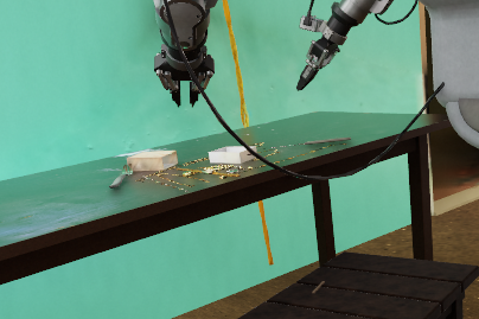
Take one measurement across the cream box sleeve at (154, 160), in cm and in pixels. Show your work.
True size ≈ 11.2 cm
Edges: (126, 162), (177, 159)
Apparent size = √((177 - 126)² + (162 - 159)²) = 51 px
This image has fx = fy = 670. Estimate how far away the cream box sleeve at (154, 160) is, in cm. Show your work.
Distance = focal length × true size / apparent size = 670 × 11.2 / 51 = 147.1 cm
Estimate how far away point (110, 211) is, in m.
1.116
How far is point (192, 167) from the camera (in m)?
1.440
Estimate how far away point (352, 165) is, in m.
1.685
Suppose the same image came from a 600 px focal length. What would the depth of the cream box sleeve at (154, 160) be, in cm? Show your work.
Distance = focal length × true size / apparent size = 600 × 11.2 / 51 = 131.8 cm
